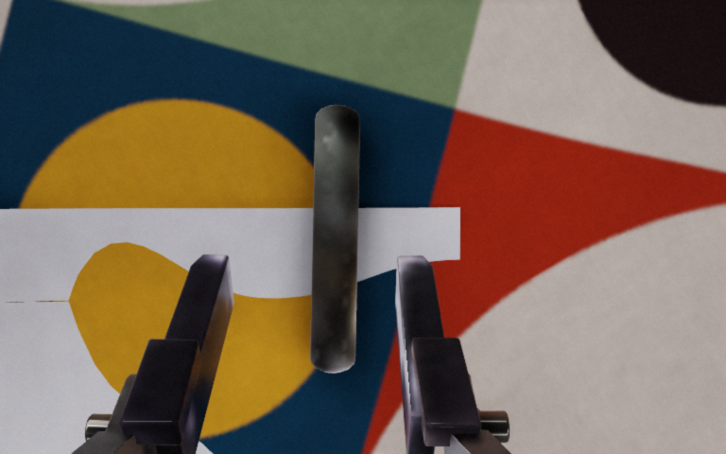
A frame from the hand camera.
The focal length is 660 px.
### Checking: how far is the dark bar at (333, 333) from pixel (52, 401)?
That's roughly 107 millimeters.

### At what distance from the camera does pixel (526, 208) appear?
Maybe 234 millimeters.

### How far does the camera sit from pixel (52, 401)?
Its depth is about 235 millimeters.

### Pixel (161, 343) vs the dark bar at (333, 333): is the first one farther from the camera? True or false?
False.

### distance from camera to pixel (722, 52)?
About 233 millimeters.

### How far does pixel (471, 61) lie from the point of view of this shot?
Somewhere near 235 millimeters.

### Tell me the distance from the viewpoint to pixel (522, 296).
234 millimeters, roughly.

